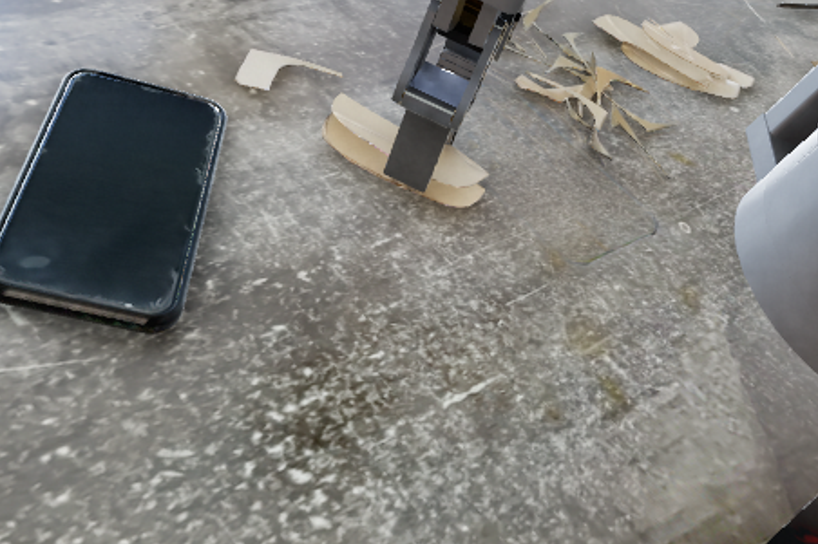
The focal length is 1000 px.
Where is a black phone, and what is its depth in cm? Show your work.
Location: (98, 232)
Edges: (16, 178), (204, 222)
Size in the image = √((204 - 16)² + (222 - 178)²) = 193 px
Real size ≈ 8.1 cm
Depth = focal length × real size / size in the image = 1000 × 8.1 / 193 = 42.0 cm
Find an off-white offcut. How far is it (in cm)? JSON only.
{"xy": [261, 67], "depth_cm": 55.7}
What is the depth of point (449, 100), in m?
0.45
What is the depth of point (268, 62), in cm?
56.3
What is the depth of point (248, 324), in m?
0.43
